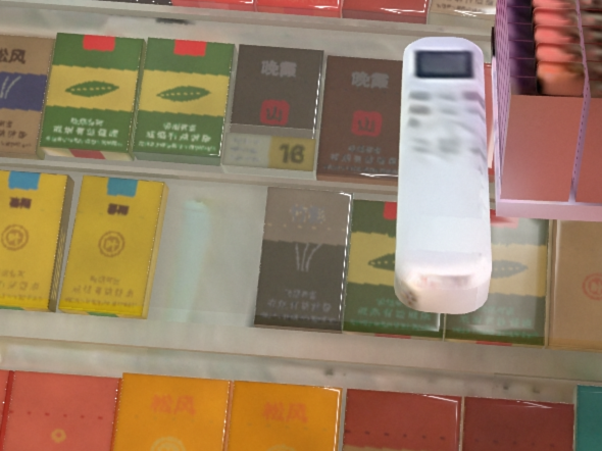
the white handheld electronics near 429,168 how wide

0.032 m

